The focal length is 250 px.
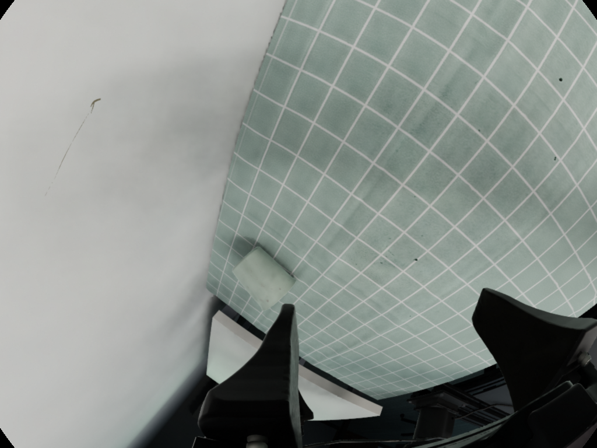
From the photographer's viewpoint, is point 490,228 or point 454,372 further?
point 454,372

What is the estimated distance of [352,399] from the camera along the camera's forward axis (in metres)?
0.604

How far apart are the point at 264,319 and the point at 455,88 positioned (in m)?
0.556

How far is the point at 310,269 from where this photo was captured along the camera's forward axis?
1.250 feet

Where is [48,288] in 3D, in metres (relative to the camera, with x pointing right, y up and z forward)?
(-0.224, -0.058, 0.138)

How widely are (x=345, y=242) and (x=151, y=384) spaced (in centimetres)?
87.1

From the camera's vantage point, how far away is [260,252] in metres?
0.378

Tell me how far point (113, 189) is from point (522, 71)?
0.379 m

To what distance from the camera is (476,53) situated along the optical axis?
0.471 feet

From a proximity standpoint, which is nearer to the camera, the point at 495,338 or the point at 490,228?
the point at 495,338

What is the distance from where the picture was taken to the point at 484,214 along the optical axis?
8.55 inches

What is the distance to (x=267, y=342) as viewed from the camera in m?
0.080

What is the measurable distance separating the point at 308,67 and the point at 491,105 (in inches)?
7.28

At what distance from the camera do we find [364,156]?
0.252 metres

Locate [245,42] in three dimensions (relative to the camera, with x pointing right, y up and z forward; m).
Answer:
(-0.053, 0.181, 0.198)

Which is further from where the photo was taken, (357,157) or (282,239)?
(282,239)

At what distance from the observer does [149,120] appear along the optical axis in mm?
167
